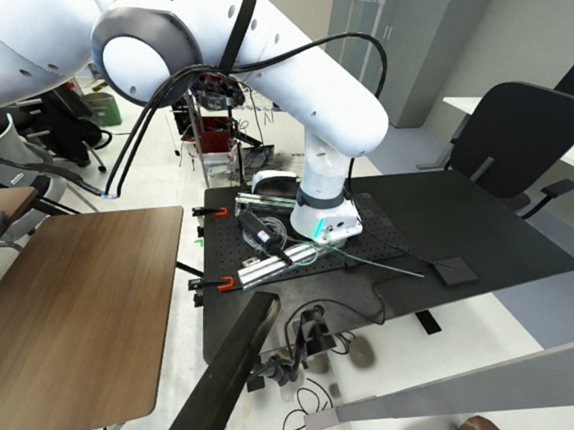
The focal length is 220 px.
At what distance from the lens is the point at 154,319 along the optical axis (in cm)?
57.5

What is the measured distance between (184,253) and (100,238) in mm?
831

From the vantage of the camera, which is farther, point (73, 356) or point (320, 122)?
point (73, 356)

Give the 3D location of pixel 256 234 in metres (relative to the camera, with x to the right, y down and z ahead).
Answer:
(-0.086, 0.055, 0.635)

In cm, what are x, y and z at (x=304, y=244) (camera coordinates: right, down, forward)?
(4.9, 8.4, 62.4)

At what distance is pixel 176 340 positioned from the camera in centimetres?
116.0

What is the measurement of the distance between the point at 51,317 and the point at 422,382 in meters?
1.515

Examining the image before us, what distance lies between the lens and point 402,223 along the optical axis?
806 mm

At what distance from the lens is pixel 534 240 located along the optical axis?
79.8cm

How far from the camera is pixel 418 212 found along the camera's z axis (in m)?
0.858

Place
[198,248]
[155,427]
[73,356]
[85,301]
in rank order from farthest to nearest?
[198,248], [155,427], [85,301], [73,356]

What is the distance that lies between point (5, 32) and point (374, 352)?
1553mm

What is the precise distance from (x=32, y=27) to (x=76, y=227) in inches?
27.72

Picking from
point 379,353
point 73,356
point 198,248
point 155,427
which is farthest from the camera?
point 198,248

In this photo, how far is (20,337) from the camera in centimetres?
52.4

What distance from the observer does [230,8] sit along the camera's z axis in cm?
28.0

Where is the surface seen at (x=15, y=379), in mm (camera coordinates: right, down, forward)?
(-580, 351, 472)

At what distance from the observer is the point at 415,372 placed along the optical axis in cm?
113.2

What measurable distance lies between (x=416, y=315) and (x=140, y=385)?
138.0 centimetres

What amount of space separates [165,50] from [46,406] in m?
0.699

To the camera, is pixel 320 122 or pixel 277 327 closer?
pixel 320 122

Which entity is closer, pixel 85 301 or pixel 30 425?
pixel 30 425

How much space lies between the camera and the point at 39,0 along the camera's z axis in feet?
0.806
